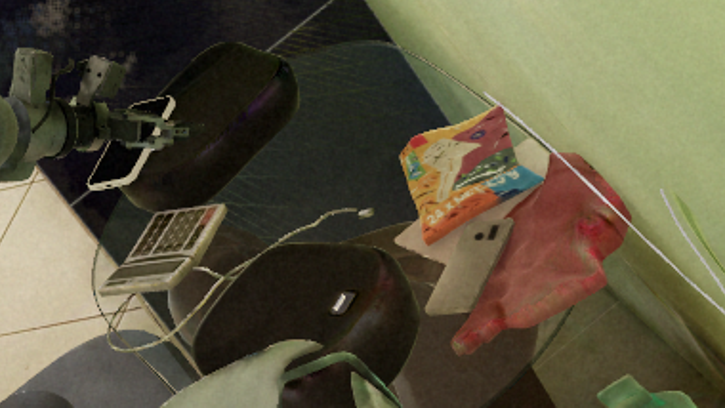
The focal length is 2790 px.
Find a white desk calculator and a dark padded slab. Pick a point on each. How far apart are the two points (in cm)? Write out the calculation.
White desk calculator: at (186, 248), depth ≈ 368.4 cm
Dark padded slab: at (178, 178), depth ≈ 374.6 cm
Gap in the image plane ≈ 9.1 cm
Depth gap = 374.6 - 368.4 = 6.2 cm
Distance = √(gap in the image plane² + depth gap²) = √(9.1² + 6.2²) = 11.0 cm
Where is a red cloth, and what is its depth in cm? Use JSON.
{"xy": [521, 292], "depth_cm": 320.2}
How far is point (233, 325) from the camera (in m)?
3.350
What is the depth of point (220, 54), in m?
3.921
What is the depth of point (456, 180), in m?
3.472
